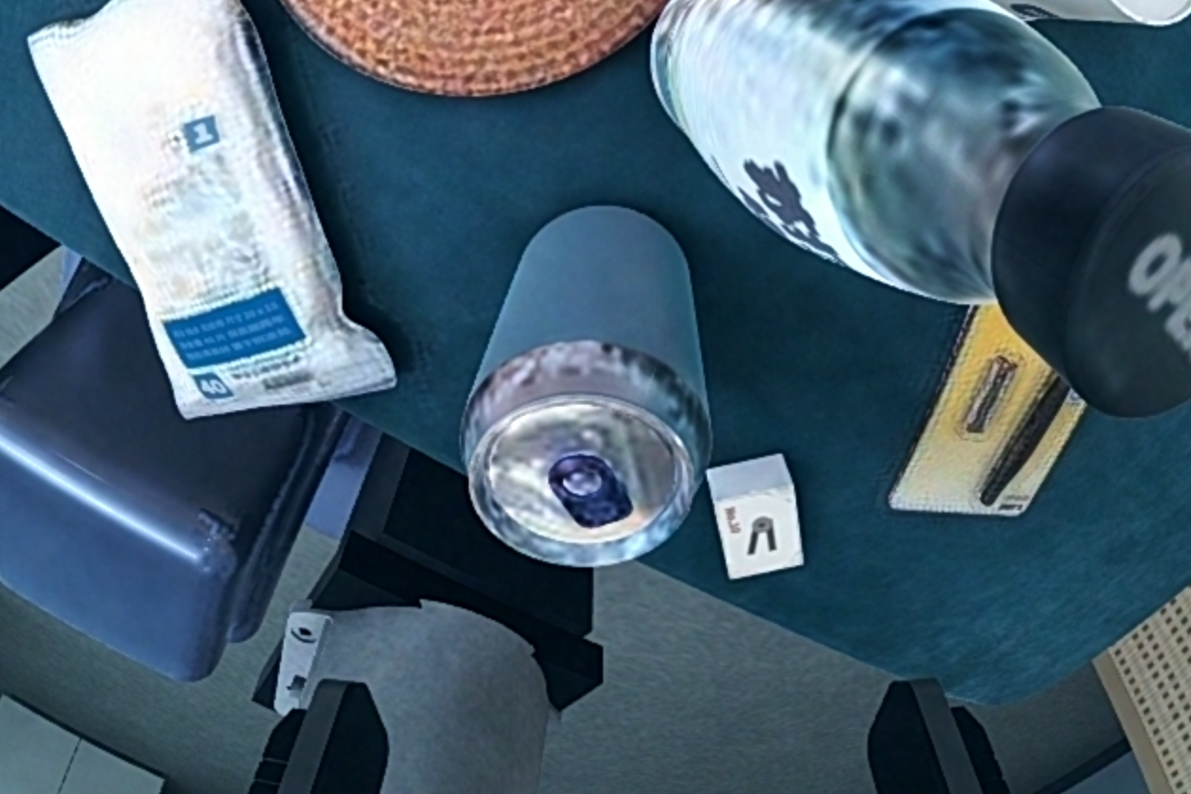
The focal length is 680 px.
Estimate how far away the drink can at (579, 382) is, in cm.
17.5
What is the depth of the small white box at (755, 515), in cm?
31.8
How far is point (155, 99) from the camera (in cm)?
18.0
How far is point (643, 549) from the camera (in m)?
0.176
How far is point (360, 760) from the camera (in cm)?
9.3
